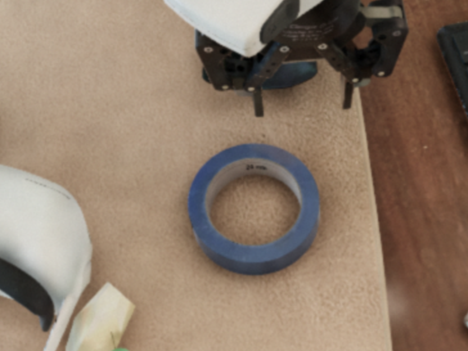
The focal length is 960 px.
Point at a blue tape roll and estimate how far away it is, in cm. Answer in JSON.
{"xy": [224, 248], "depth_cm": 76.9}
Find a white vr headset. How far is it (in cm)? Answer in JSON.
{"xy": [48, 260], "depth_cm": 70.4}
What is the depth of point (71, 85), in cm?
88.3
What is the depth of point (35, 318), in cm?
77.5
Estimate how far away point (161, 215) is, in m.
0.82
